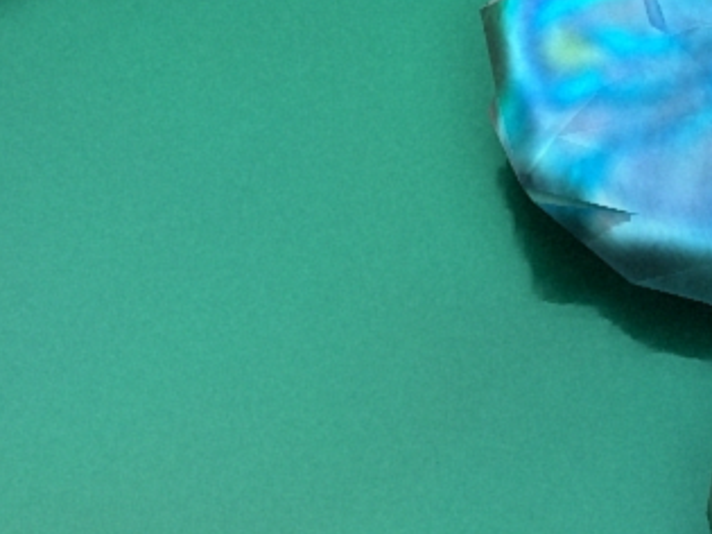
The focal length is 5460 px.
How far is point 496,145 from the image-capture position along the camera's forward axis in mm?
639

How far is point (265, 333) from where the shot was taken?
62.3 centimetres

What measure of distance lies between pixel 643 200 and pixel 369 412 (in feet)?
0.129

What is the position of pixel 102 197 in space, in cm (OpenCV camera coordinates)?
(-2.9, -0.8, 63.3)

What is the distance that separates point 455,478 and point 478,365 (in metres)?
0.015

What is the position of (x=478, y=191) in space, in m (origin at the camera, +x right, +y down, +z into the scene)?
(0.014, -0.009, 0.635)

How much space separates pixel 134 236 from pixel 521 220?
0.147 ft

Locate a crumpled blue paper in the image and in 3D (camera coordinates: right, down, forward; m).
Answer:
(620,28), at (0.030, -0.027, 0.623)

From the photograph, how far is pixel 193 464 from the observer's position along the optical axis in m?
0.613

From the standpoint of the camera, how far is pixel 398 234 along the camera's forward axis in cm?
63.1

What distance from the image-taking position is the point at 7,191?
633 millimetres

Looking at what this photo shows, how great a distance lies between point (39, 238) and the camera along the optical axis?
62.9 centimetres

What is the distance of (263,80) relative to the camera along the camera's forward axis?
0.643 m

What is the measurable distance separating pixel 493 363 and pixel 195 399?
0.034m

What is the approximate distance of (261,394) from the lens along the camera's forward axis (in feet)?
2.030
